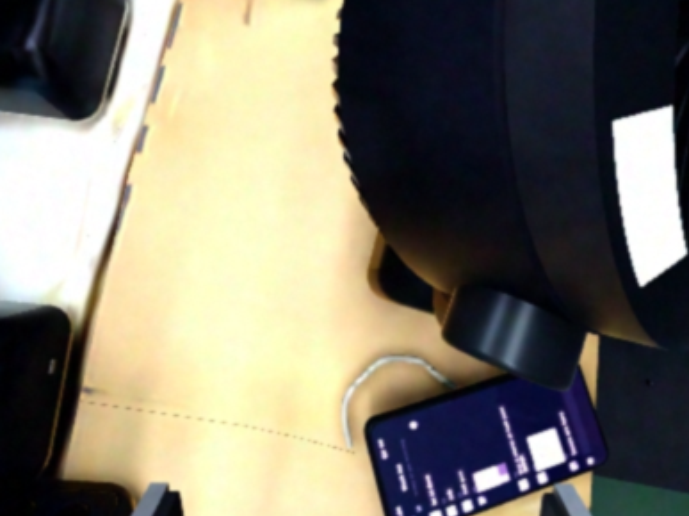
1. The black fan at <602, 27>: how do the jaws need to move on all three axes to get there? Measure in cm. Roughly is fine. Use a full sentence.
The arm brings its fingertips to the black fan at <602, 27> by translating the gripper 4cm to the right, 10cm up and 1cm forward.
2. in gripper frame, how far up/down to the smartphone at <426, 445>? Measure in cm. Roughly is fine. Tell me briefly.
It's 13cm down.
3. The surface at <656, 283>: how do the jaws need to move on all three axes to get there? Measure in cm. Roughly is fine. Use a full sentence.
The arm brings its fingertips to the surface at <656, 283> by translating the gripper 7cm to the right, 5cm up and 1cm forward.
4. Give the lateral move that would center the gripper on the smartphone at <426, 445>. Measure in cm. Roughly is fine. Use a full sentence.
The side offset from the fingertips to the smartphone at <426, 445> works out to 5cm to the right.
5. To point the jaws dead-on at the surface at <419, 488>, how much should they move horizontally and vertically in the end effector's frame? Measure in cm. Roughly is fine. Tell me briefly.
Move 4cm to the right and 16cm down.
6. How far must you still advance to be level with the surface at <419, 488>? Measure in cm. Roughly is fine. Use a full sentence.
The surface at <419, 488> lies ahead of the gripper tips, along the gripper axis, by 13cm.
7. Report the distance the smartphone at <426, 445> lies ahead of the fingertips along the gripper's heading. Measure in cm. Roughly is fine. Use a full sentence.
To be level with the smartphone at <426, 445>, the gripper must still advance 14cm.
